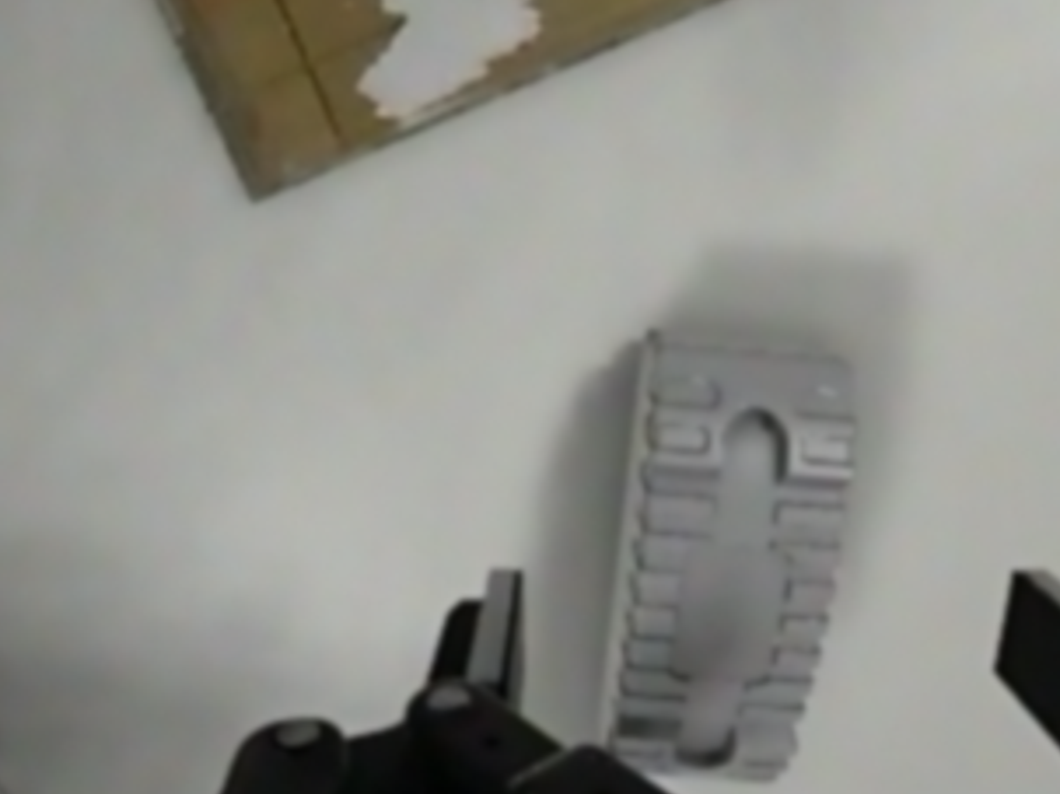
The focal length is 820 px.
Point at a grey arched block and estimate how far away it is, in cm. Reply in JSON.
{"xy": [764, 449], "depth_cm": 21.7}
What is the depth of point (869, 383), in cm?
25.2
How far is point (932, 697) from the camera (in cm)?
28.8
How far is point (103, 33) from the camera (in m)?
0.225
